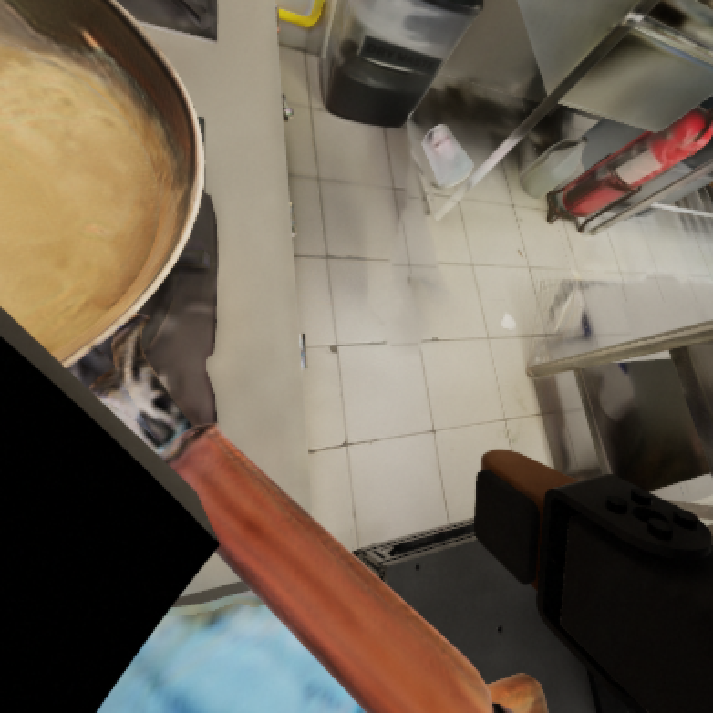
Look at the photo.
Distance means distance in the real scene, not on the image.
Tell me how far it is between pixel <77, 203> and pixel <558, 613>. Use a full sentence.
Answer:
The real-world distance between pixel <77, 203> and pixel <558, 613> is approximately 0.293 m.
Estimate how far from the lens pixel <154, 394> is. Use a full sentence.
Answer:
Along the camera's viewing axis, pixel <154, 394> is 0.136 m out.
What's the distance from my viewpoint to pixel <179, 177>? Use a full sentence.
Answer:
The distance from the camera to pixel <179, 177> is 0.214 m.
What's the z-distance of pixel <77, 203> from the camera? Use a full sentence.
Answer:
Looking through the camera, pixel <77, 203> is about 0.216 m away.
whether pixel <241, 659> is farther from the viewer than pixel <558, 613>
Answer:
yes
